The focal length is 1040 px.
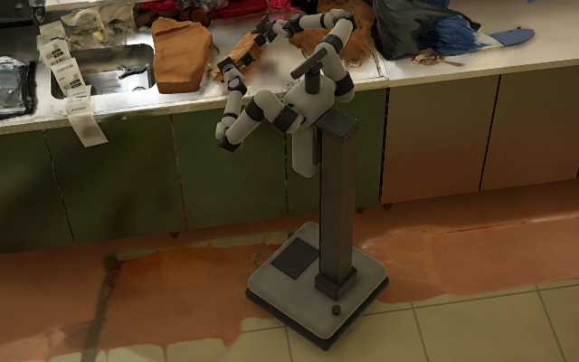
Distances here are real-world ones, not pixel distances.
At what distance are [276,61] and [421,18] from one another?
2.126 ft

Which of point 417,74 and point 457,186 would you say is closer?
point 417,74

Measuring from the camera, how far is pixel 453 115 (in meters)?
4.653

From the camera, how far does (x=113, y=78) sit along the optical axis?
4604 millimetres

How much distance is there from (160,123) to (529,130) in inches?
67.47

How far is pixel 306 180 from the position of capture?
4.822m

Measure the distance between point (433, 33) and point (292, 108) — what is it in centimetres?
92.3

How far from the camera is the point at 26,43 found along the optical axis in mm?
4608

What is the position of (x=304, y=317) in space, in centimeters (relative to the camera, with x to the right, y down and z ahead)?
(6.6, 60.0, 456.5)

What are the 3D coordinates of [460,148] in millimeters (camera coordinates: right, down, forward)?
(795, -150, 4830)

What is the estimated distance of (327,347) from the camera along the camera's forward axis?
4.580m

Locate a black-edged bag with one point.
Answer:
(4,118)

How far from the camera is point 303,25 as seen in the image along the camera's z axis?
4.300 m

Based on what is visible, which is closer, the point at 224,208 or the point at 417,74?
the point at 417,74

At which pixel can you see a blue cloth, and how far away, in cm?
[451, 36], 447.0 cm

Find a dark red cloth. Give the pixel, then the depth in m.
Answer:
(255,8), 4.700 m

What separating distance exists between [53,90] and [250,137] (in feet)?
2.854

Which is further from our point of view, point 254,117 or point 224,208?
point 224,208

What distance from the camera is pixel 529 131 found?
481.7 cm

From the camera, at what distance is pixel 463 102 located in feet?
15.098
